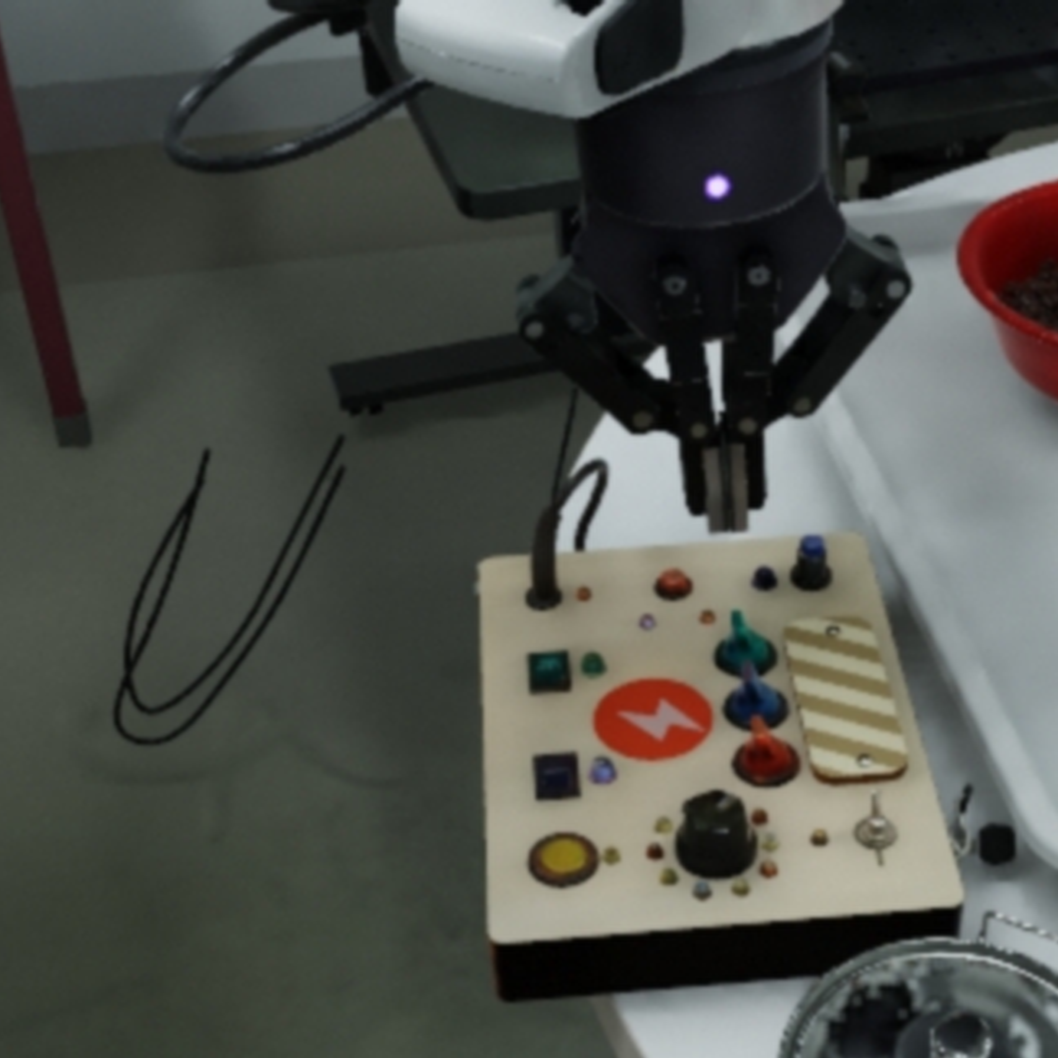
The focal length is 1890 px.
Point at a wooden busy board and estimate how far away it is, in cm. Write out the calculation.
Pixel: (641, 772)
Opposite edges: (483, 780), (923, 749)
Span in pixels = √((923 − 483)² + (780 − 749)²) = 441 px
True span ≈ 14.9 cm
Depth = focal length × true span / span in pixels = 1890 × 14.9 / 441 = 63.9 cm
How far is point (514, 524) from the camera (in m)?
2.014
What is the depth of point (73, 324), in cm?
234.4
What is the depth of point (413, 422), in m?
2.164
